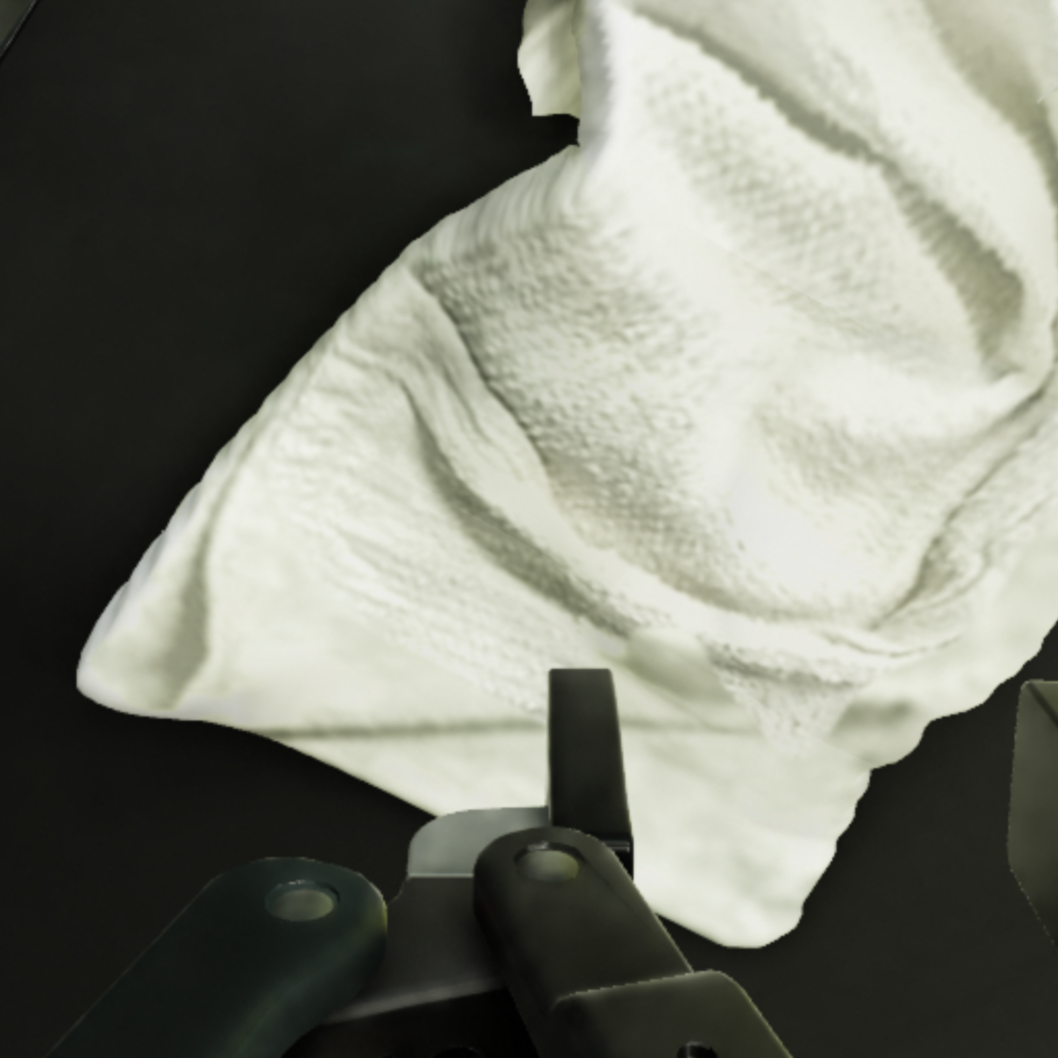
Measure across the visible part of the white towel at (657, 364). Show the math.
Actual size ≈ 16.6 cm
Edges: (442, 219), (1049, 630)
Size in the image = √((1049 - 442)² + (630 - 219)²) = 733 px
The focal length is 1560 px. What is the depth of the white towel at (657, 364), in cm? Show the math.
Distance = focal length × actual size / size in the image = 1560 × 16.6 / 733 = 35.3 cm
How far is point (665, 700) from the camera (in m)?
0.38
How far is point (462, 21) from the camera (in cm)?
36.3
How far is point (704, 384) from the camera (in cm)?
34.0
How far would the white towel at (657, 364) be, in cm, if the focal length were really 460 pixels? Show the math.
Distance = focal length × actual size / size in the image = 460 × 16.6 / 733 = 10.4 cm
